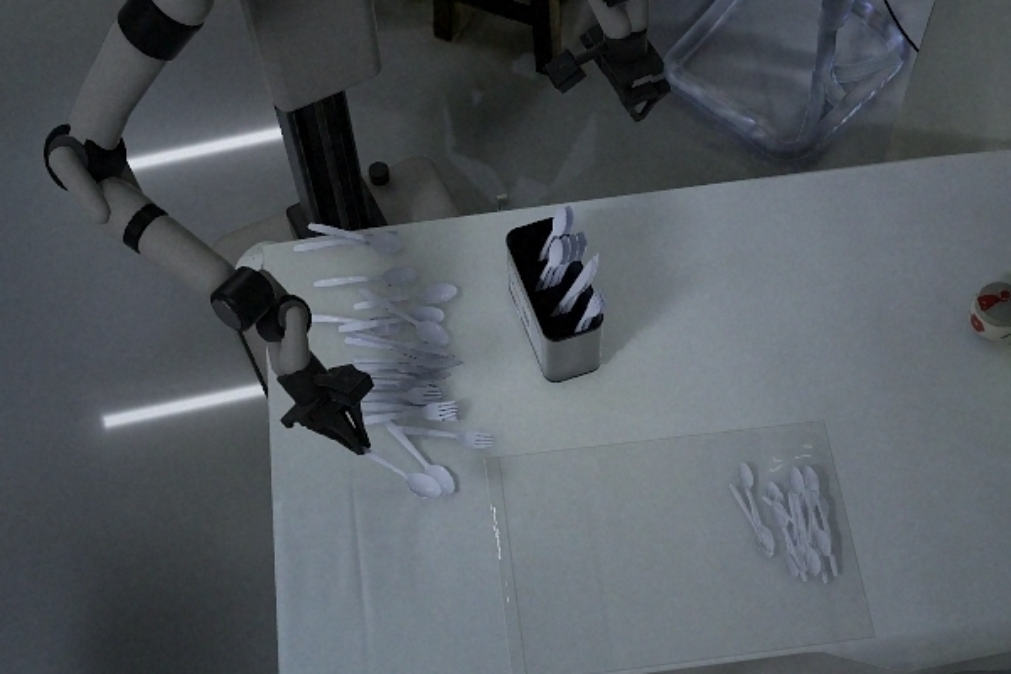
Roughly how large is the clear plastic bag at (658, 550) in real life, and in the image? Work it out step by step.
Physical span ≈ 45.6 cm
Edges: (497, 572), (849, 526)
Span in the image = √((849 − 497)² + (572 − 526)²) = 355 px
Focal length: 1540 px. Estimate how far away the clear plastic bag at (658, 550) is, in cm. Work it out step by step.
Distance from the camera = focal length × physical span ÷ span in the image = 1540 × 45.6 ÷ 355 = 197.8 cm
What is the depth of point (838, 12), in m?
3.001
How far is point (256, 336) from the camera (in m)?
2.802
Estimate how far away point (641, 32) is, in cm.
195.5
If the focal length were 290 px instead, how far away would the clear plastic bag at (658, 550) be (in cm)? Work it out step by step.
Distance from the camera = focal length × physical span ÷ span in the image = 290 × 45.6 ÷ 355 = 37.3 cm
